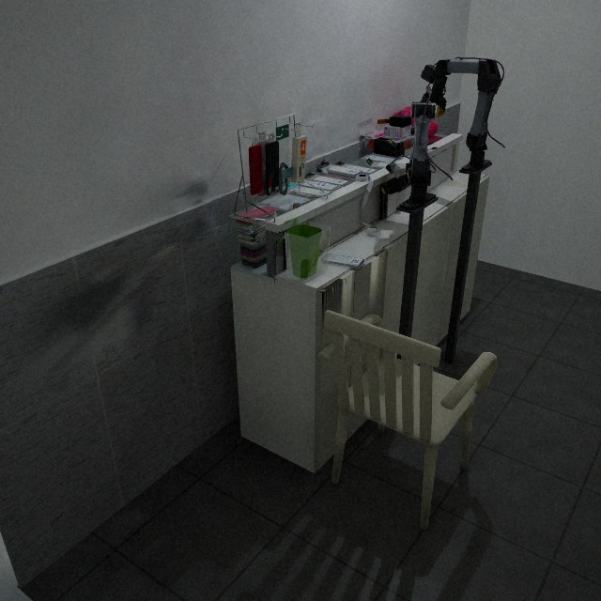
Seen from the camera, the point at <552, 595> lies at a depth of 6.9 ft.
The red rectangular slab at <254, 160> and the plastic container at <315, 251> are 1.3 ft apart.
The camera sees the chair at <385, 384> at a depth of 7.0 ft.
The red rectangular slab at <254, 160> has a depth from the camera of 7.1 ft.
